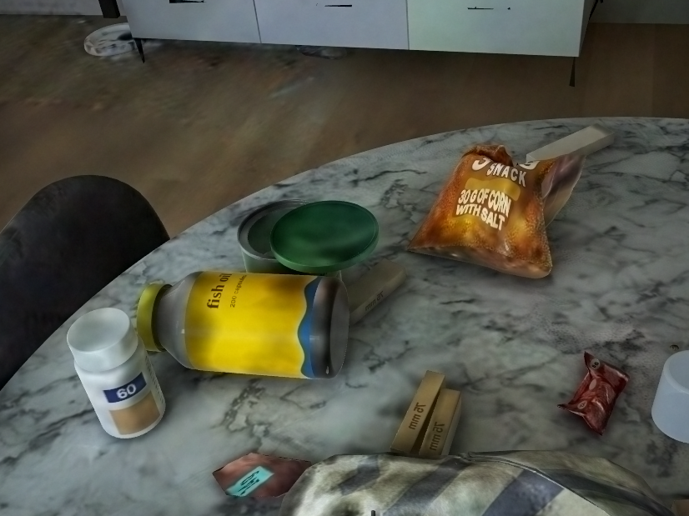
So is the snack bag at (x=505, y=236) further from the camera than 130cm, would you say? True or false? false
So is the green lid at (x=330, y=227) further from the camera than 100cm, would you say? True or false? false
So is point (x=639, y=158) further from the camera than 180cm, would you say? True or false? false
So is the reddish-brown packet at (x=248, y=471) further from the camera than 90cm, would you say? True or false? false
